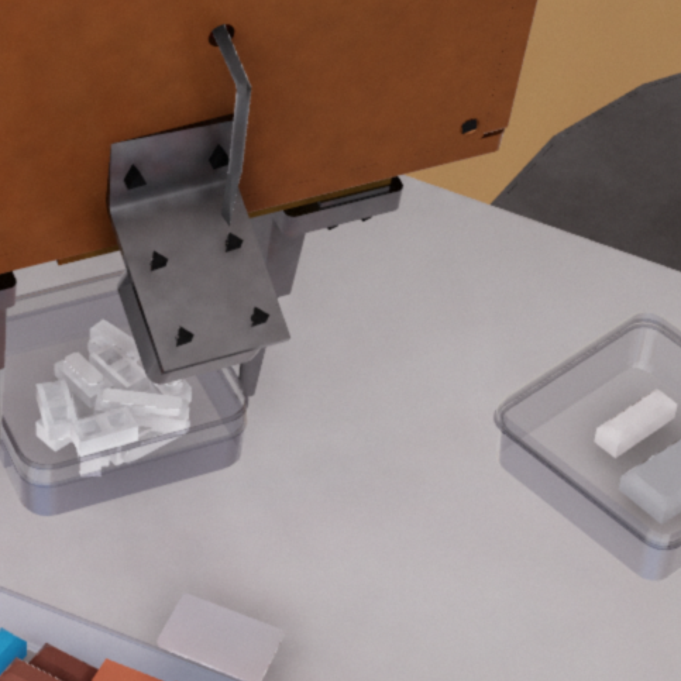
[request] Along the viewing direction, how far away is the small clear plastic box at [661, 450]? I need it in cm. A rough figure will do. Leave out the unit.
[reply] 60
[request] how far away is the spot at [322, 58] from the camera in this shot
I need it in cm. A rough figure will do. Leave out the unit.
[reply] 51
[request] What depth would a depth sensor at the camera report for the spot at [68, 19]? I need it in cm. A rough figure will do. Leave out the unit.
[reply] 47
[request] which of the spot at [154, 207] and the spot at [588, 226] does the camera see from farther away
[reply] spot at [588, 226]
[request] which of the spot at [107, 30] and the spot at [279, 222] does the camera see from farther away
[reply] spot at [279, 222]
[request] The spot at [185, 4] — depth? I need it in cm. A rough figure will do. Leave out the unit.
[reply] 48
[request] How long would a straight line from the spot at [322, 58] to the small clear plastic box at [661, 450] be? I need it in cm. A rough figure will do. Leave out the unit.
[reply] 15
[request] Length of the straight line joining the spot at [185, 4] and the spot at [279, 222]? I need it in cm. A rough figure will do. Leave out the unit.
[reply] 8
